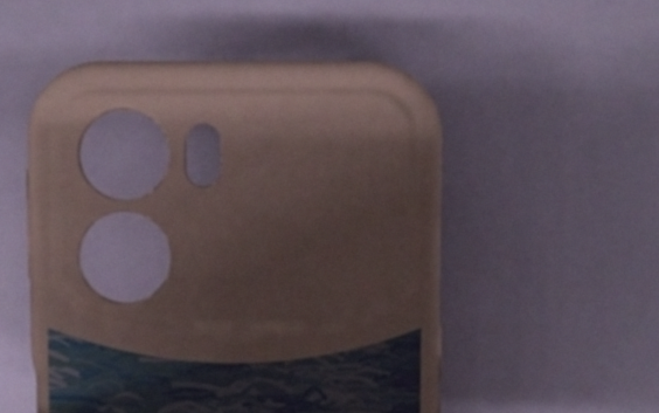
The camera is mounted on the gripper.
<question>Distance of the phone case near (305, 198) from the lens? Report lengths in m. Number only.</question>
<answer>0.185</answer>
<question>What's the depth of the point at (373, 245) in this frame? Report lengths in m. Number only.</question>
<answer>0.186</answer>
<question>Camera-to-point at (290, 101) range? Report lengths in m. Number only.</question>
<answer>0.184</answer>
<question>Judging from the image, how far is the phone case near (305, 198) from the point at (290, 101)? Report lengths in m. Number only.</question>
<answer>0.019</answer>
